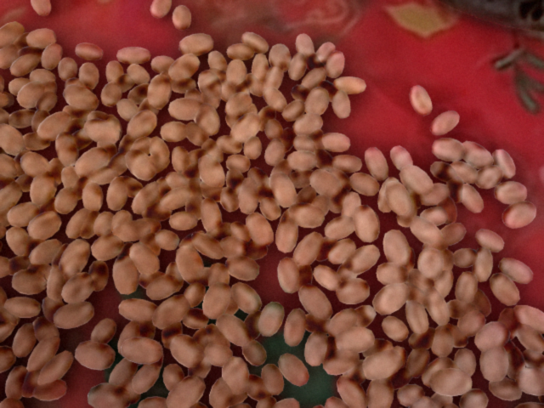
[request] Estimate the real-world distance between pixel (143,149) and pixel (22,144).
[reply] 3.4 centimetres.
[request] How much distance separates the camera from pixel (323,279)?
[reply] 13.7 centimetres.
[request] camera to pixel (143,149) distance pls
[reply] 14.7 centimetres.
